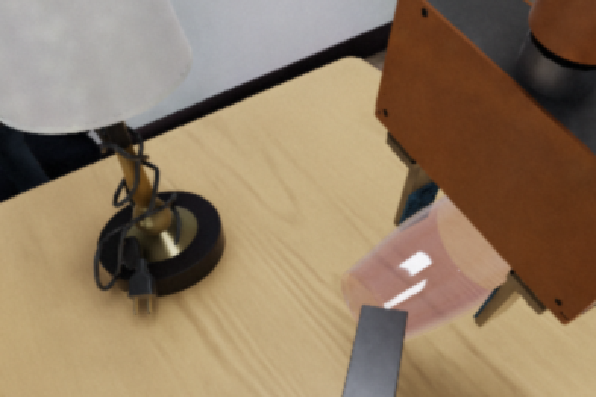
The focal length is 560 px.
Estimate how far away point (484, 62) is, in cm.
23.4
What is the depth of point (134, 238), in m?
0.538
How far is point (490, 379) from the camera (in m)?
0.460
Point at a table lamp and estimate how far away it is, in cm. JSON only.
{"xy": [61, 44], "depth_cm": 35.4}
